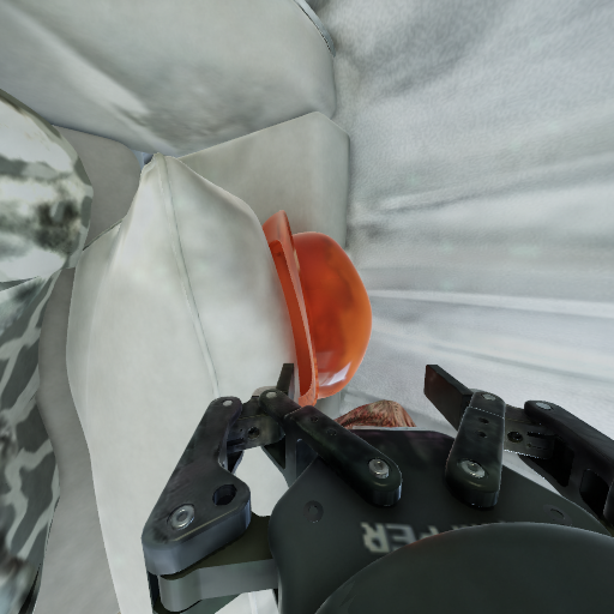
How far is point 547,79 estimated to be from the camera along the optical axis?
23.9 centimetres

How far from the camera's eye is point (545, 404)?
0.099 meters

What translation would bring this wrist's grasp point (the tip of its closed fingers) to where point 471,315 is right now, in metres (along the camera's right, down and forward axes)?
(0.192, -0.032, 0.152)

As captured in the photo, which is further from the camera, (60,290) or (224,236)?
(60,290)

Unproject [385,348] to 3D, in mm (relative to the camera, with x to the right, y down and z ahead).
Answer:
(137, 72, 402)

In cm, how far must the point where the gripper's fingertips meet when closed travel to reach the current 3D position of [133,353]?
17.5

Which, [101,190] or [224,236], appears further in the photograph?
[101,190]

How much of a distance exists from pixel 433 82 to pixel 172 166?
1.113ft

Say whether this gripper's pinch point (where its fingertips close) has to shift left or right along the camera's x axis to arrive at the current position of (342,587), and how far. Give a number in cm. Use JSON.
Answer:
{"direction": "left", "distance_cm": 2.9}

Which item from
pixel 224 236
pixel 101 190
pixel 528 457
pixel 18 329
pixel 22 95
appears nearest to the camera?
pixel 528 457

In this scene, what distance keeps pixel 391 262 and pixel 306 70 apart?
26.1 centimetres

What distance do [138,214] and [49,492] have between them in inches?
17.85

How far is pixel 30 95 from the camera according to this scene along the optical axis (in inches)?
12.04

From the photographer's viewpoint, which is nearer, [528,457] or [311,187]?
[528,457]

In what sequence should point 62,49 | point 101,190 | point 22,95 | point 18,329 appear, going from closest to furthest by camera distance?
point 62,49
point 18,329
point 22,95
point 101,190

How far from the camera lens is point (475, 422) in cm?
8.2

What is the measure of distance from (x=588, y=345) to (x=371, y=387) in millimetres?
294

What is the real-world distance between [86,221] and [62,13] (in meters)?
0.204

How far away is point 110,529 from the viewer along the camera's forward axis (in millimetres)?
228

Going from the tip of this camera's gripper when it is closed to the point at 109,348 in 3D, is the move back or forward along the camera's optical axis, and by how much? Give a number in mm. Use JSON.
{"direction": "forward", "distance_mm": 37}

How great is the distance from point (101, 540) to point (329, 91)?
877 millimetres

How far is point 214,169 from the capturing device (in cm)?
39.4

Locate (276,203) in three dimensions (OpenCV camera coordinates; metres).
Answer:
(-0.047, -0.159, 0.355)

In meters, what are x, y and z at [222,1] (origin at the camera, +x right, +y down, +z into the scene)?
(-0.083, -0.299, 0.226)

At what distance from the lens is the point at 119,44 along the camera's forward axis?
22.7 cm

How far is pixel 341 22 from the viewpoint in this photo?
0.294 meters

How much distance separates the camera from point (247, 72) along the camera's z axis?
0.259 metres
